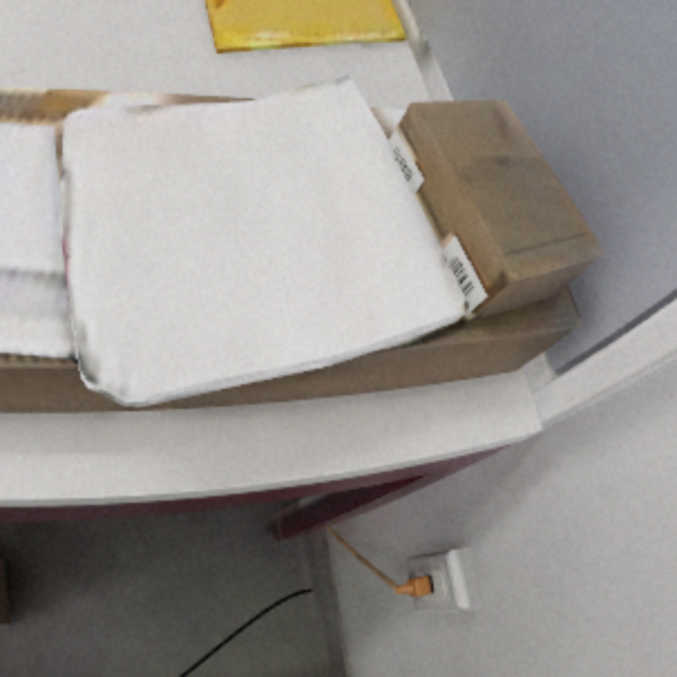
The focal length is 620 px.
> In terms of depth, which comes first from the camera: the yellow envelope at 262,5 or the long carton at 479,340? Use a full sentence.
Comparing the yellow envelope at 262,5 with the long carton at 479,340, the nearer to the camera is the long carton.
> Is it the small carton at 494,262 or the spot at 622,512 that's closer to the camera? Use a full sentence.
In this photo, of the small carton at 494,262 and the spot at 622,512, the one closer to the camera is the small carton at 494,262.
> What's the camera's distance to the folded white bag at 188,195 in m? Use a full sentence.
From where the picture was taken, the folded white bag at 188,195 is about 0.315 m away.
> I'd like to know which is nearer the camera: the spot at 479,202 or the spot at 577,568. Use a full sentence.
In the depth comparison of the spot at 479,202 and the spot at 577,568, the closer one is the spot at 479,202.
